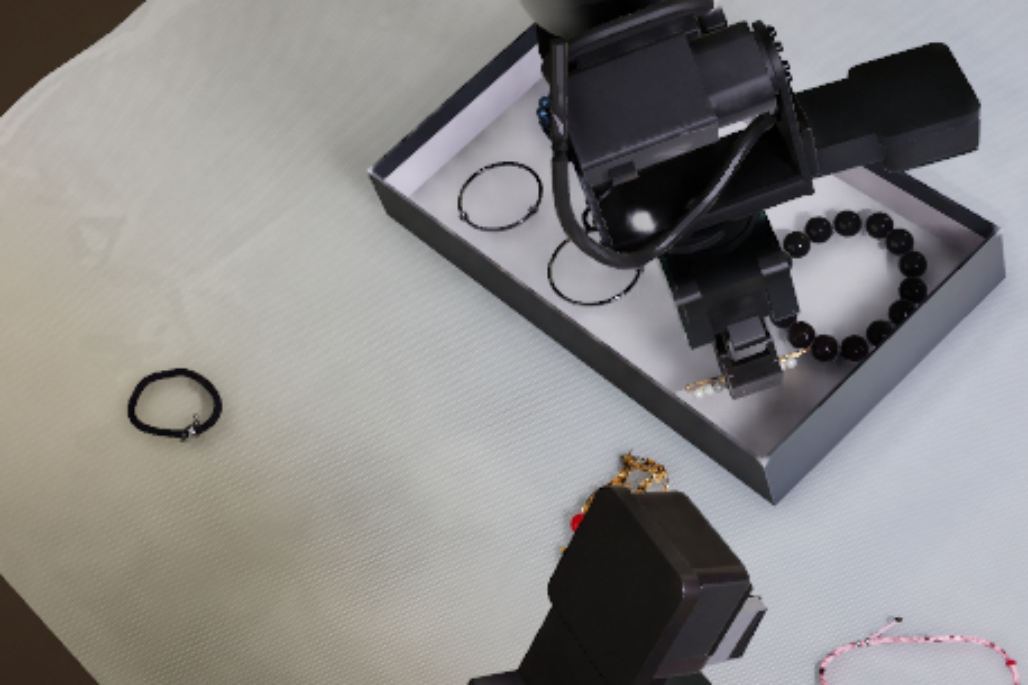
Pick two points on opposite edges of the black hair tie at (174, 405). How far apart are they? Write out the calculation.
Actual span ≈ 4.2 cm
Edge pixels: (167, 437), (184, 368)
Apparent span = sqrt((184 - 167)^2 + (437 - 368)^2) = 71 px
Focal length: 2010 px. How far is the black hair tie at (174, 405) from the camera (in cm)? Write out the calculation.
Distance = focal length * actual span / apparent span = 2010 * 4.2 / 71 = 118.9 cm
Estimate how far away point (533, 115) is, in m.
1.206
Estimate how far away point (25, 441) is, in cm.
118.0
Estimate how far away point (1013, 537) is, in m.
0.952
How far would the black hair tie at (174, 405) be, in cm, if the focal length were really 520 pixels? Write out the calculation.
Distance = focal length * actual span / apparent span = 520 * 4.2 / 71 = 30.8 cm
